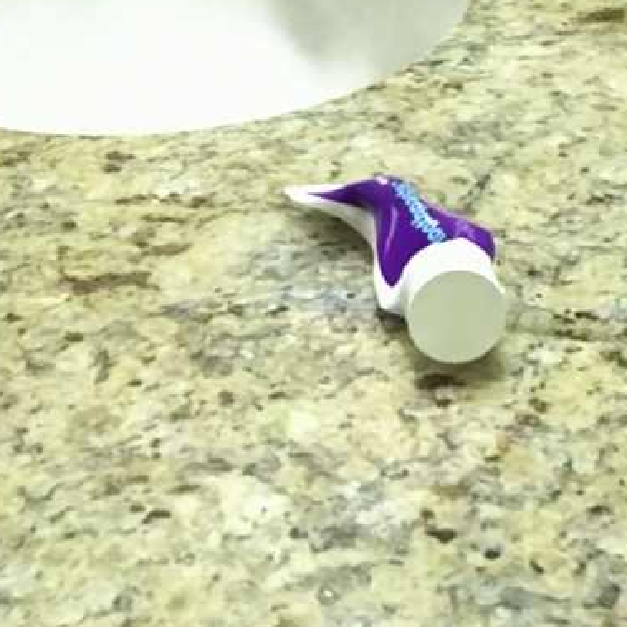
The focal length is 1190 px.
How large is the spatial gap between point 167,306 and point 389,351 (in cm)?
8.5

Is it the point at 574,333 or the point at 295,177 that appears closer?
the point at 574,333

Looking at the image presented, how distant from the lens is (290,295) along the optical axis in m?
0.424

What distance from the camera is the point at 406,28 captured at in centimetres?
86.4

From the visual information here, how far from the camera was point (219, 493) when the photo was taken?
342mm

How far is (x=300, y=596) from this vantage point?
0.306m

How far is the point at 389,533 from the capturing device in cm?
32.1

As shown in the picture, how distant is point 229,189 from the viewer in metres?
0.493

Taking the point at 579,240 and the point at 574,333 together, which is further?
the point at 579,240

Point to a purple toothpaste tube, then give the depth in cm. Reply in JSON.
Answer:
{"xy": [457, 268], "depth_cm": 35.9}

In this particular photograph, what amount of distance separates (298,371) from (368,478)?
0.058 metres

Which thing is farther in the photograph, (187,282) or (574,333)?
(187,282)

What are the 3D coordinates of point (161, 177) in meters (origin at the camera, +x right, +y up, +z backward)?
(-0.063, 0.057, -0.507)

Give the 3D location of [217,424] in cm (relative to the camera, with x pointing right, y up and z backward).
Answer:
(-2.9, -3.4, -36.8)

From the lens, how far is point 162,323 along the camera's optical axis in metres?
0.417

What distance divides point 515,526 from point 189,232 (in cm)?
20.1

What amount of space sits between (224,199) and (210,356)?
0.353 ft

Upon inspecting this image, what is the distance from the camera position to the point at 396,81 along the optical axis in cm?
56.8
